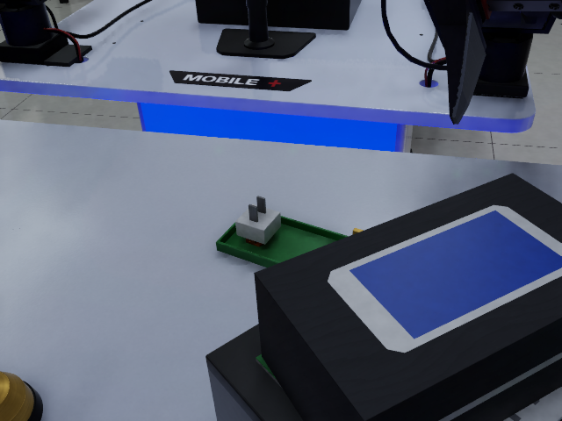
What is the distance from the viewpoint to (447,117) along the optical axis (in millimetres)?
628

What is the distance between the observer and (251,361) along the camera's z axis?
0.813 feet

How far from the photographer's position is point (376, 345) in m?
0.19

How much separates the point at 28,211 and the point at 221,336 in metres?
0.23

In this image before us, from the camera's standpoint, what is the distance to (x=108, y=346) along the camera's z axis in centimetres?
38.2

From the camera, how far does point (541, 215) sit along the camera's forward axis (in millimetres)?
239

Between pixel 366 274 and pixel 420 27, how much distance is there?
2.306 feet

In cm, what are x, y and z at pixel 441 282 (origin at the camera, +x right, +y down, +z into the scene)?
(5.7, 2.6, 21.0)

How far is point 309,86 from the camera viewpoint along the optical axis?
27.31 inches

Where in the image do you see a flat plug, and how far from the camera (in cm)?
(256, 220), 44.1 cm

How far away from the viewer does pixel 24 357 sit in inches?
14.88

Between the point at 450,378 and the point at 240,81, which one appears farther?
the point at 240,81

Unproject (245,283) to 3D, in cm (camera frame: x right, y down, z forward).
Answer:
(-2.6, 5.3, 42.5)

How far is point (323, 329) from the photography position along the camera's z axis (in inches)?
7.65

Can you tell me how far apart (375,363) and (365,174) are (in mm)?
362

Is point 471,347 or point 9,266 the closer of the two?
point 471,347

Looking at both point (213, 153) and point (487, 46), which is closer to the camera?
point (213, 153)

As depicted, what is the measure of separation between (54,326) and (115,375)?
0.07 m
